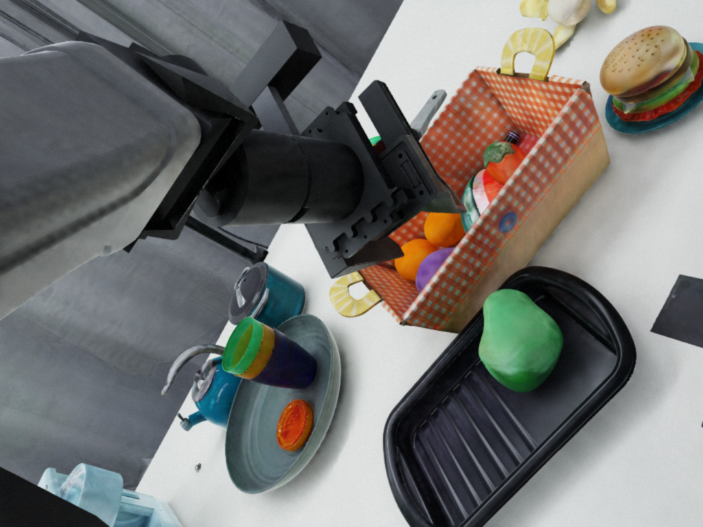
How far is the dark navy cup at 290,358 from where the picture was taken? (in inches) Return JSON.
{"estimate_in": 26.5}
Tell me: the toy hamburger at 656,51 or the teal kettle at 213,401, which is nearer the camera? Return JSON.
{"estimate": "toy hamburger"}
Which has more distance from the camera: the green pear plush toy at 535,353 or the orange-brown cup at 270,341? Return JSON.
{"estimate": "orange-brown cup"}
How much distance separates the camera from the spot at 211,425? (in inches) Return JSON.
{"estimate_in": 35.6}
